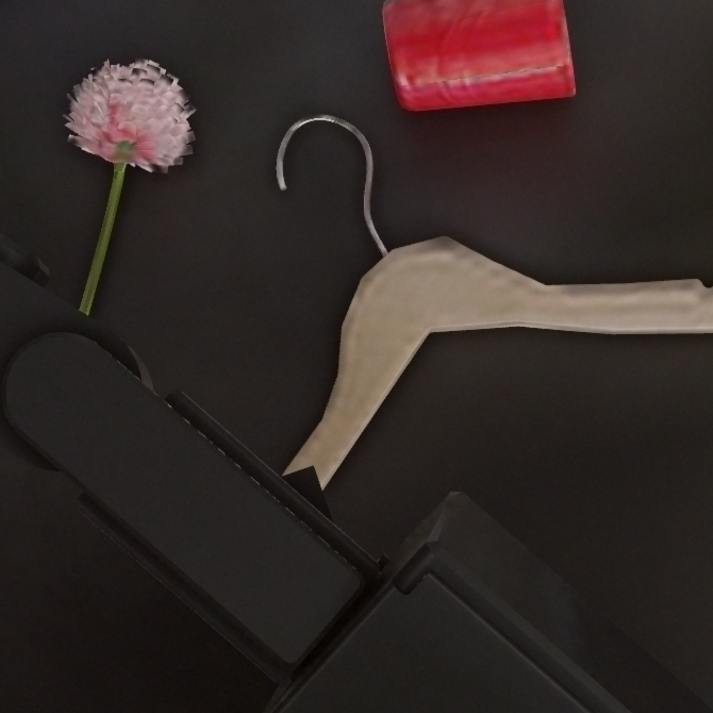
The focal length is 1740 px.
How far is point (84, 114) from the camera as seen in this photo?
92.1 centimetres

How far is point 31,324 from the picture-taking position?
637 mm

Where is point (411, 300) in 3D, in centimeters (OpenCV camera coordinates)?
(2.8, -2.9, 89.9)

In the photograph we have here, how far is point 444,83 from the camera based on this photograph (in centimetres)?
89.6

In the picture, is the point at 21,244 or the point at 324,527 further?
the point at 21,244

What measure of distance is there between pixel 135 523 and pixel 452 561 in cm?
11.4

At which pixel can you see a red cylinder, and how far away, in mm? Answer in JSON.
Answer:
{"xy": [486, 21], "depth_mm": 882}

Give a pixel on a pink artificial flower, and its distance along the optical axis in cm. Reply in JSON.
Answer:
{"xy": [120, 105], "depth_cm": 90.9}

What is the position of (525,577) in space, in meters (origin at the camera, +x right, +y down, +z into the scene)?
(0.063, 0.082, 0.649)

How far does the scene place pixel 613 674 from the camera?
24.77 inches

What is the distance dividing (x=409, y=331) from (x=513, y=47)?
0.502 feet

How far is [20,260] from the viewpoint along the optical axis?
0.653m

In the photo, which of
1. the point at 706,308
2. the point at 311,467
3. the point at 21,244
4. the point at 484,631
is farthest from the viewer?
the point at 706,308

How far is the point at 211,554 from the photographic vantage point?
622 mm

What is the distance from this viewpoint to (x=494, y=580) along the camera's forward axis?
0.621m

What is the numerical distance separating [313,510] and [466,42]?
33.7cm

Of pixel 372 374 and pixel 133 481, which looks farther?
pixel 372 374

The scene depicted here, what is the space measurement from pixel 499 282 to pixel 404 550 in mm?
272

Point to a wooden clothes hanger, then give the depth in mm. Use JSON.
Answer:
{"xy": [449, 275], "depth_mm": 902}

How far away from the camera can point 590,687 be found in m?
0.607
